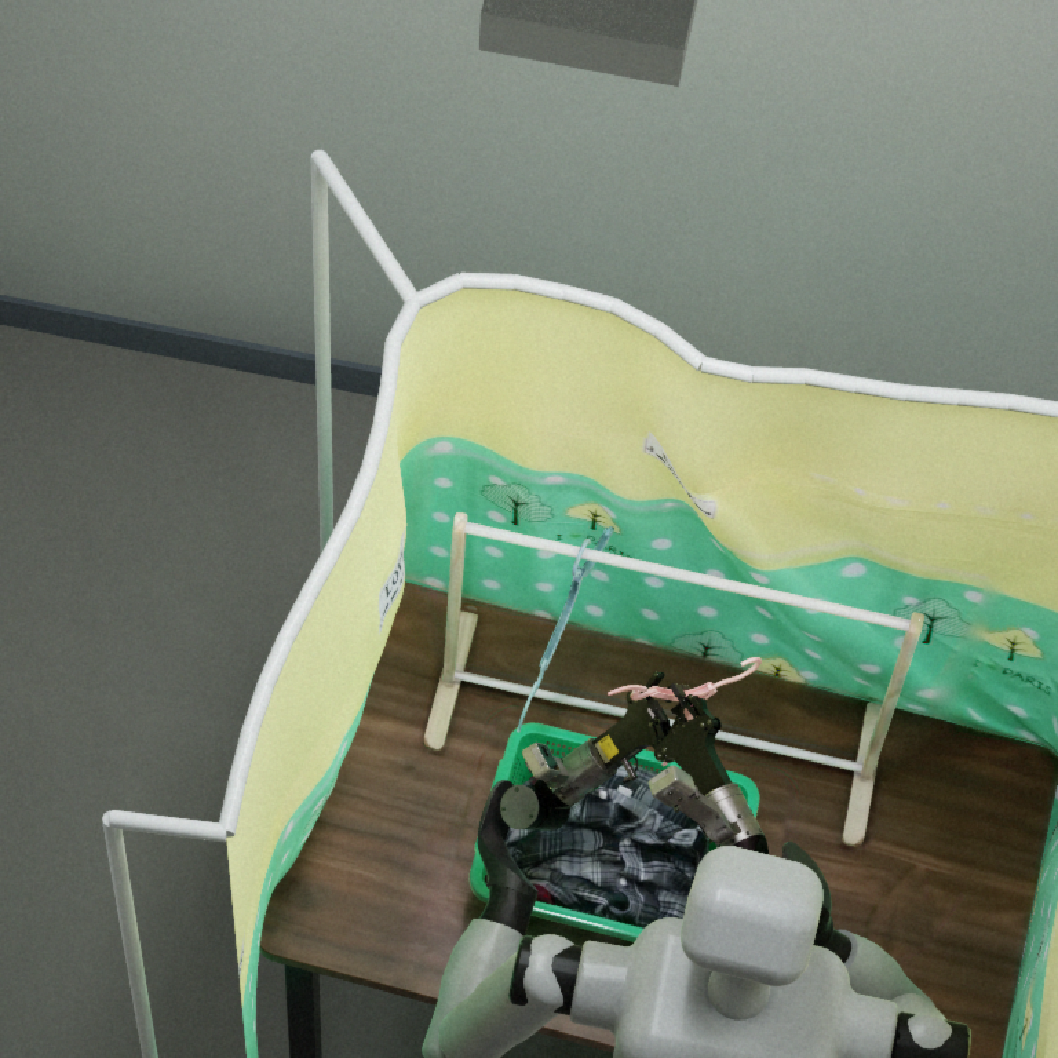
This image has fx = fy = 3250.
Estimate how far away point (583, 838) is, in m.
4.355
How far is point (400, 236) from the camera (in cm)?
525.5
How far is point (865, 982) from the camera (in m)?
4.044
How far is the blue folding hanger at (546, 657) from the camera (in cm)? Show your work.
Physical size ≈ 23.7 cm
Edge pixels: (517, 731), (584, 563)
Size in pixels = √((584 − 517)² + (731 − 563)²) = 181 px
Depth = focal length × physical size ÷ size in pixels = 3250 × 23.7 ÷ 181 = 425.6 cm
